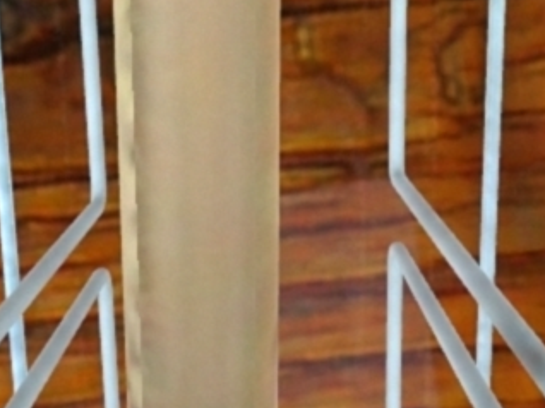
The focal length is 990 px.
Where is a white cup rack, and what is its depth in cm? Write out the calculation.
Location: (175, 316)
Endpoints: (121, 238), (278, 238)
Apparent size = 278 - 121 = 157 px
Actual size ≈ 1.4 cm
Distance = focal length × actual size / apparent size = 990 × 1.4 / 157 = 8.8 cm
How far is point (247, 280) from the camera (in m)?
0.086
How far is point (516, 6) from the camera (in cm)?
28.9
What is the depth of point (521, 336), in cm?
13.9
